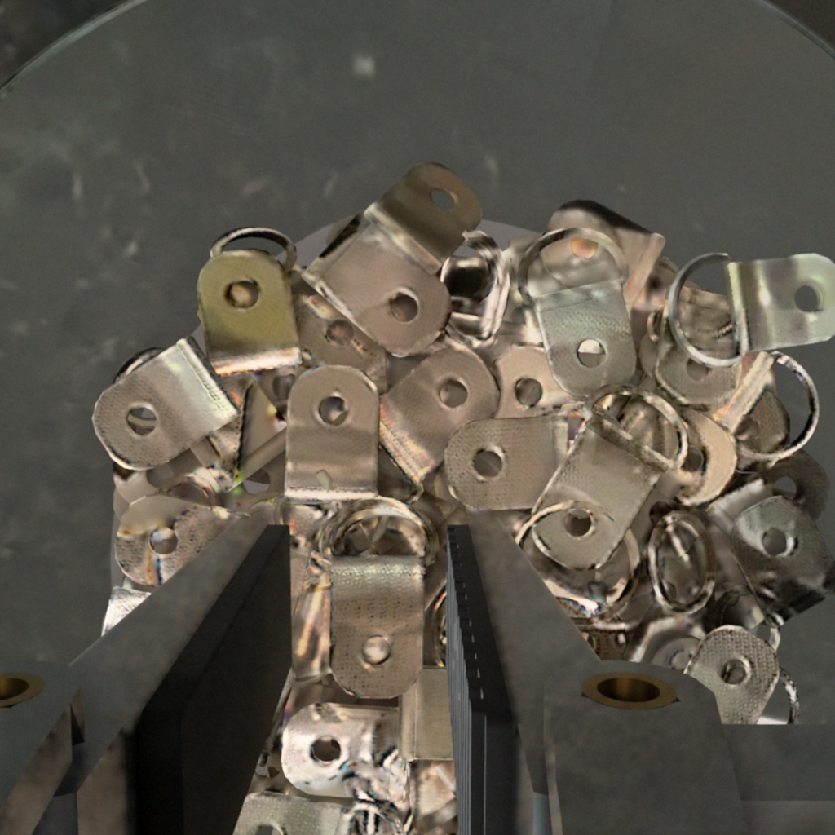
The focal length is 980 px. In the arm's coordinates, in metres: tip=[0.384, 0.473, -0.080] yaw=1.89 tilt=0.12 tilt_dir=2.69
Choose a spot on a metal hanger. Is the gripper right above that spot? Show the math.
Metal hanger: at (394, 600)
Where the gripper would land: (365, 576)
Gap right in the picture ≈ 0.004 m
Gap up in the picture ≈ -0.003 m
Picture right, in the arm's axes = (cos(yaw), sin(yaw)) = (cos(1.89), sin(1.89)) = (-0.314, 0.949)
Picture up, in the arm's axes = (-sin(yaw), cos(yaw)) = (-0.949, -0.314)
Move = gap right × picture right + gap up × picture up = 0.004 × (-0.314, 0.949) + (-0.003) × (-0.949, -0.314) = (0.002, 0.005) m
New position = tip + move = (0.384, 0.473) + (0.002, 0.005) = (0.386, 0.478) m
Length of the move = √(0.002² + 0.005²) = 0.005 m
Lined up (within 0.02 m)? 0.005 < 0.02, so yes
